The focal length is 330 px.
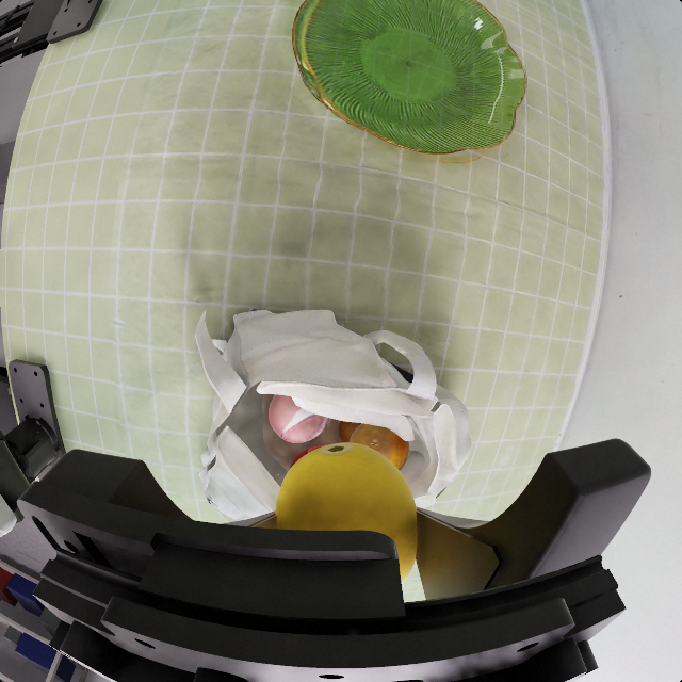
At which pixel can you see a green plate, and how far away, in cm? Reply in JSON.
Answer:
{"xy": [402, 94], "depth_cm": 25.3}

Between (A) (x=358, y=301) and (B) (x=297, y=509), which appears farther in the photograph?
(A) (x=358, y=301)

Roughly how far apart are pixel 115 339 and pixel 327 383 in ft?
0.79

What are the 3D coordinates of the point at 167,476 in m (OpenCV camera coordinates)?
(-0.201, 0.158, 0.326)

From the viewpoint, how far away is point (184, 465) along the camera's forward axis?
32.4 cm

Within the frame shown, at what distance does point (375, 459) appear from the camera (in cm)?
12.3

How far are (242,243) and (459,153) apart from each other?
228 millimetres

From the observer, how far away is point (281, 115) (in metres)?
0.25

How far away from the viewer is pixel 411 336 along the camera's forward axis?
1.044 feet

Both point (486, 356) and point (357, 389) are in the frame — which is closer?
point (357, 389)

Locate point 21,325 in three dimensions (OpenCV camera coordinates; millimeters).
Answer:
(-372, -18, 259)

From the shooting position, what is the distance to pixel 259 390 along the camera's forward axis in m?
0.20

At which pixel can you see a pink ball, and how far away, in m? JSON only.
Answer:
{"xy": [307, 423], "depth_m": 0.237}

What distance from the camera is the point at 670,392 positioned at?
224 millimetres

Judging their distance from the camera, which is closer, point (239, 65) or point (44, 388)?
point (239, 65)

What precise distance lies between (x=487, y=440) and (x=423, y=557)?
296mm

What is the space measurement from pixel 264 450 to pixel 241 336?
0.408ft

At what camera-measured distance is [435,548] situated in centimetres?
9.6

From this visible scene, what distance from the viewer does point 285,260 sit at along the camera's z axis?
0.938ft
